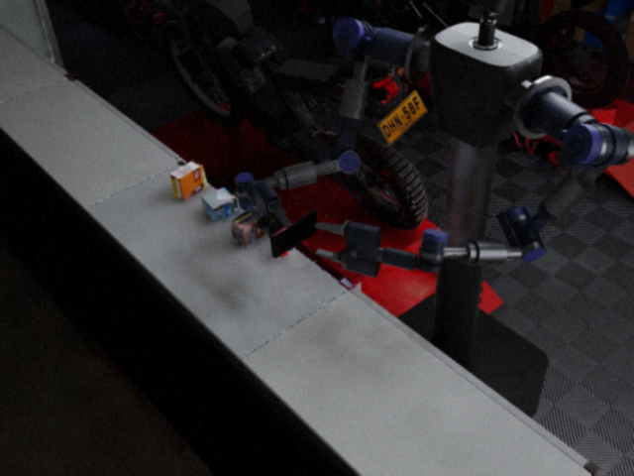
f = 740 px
Not the pixel distance, the real one: how far is the black smartphone at (x=289, y=239) from the point at (x=320, y=70), in centimetres? Return JSON.
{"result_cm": 143}

Which is the more distant of the point at (x=232, y=196) and the black smartphone at (x=289, y=239)? Return JSON.
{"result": "point at (x=232, y=196)"}

How far off is the black motorcycle at (x=285, y=104) from the point at (x=417, y=282), in centimetres? Return JSON.
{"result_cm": 111}

I need to know which of the point at (x=468, y=164) and the black motorcycle at (x=285, y=104) is farther from the camera. Return JSON.
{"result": "black motorcycle at (x=285, y=104)"}

What is the depth value of the point at (x=320, y=70), in centimetres? Return JSON.
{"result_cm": 327}

Which of these is closer to the viewer: the point at (x=234, y=333) or the point at (x=417, y=282)? Return JSON.
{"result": "point at (x=234, y=333)"}

Find the depth of the point at (x=295, y=462). Answer in centimetres. Return JSON.
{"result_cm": 204}

